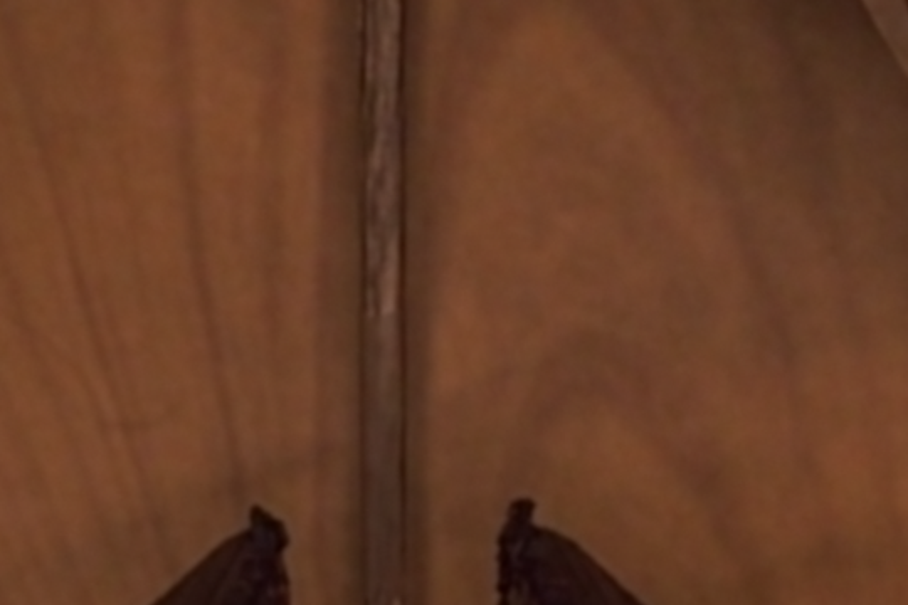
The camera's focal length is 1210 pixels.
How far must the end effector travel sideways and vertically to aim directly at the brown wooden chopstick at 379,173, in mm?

Left 2 mm, then up 34 mm

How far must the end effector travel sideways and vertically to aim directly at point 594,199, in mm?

Right 21 mm, then up 30 mm

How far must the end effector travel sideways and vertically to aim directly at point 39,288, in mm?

Left 41 mm, then up 19 mm

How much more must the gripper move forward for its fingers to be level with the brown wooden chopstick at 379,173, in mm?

~22 mm

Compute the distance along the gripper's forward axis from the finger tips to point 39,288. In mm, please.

~28 mm

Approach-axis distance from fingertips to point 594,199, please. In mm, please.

~27 mm

